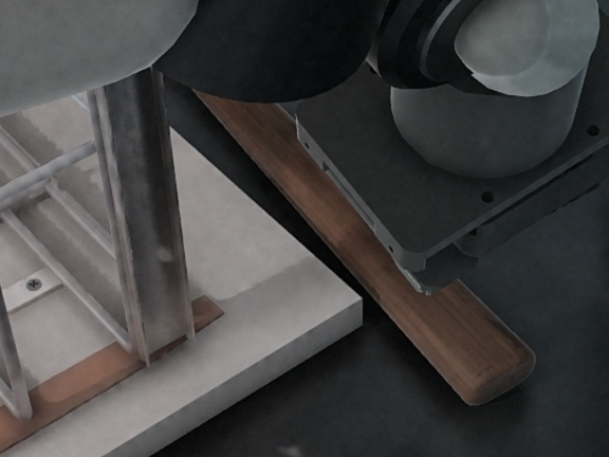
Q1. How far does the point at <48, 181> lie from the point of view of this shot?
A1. 62.2 centimeters from the camera.

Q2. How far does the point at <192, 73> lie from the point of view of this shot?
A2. 30.3 centimeters from the camera.

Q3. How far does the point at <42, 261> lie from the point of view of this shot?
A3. 59.4 centimeters from the camera.

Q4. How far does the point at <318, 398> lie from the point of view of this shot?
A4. 56.7 centimeters from the camera.

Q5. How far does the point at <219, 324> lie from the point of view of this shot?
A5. 57.3 centimeters from the camera.

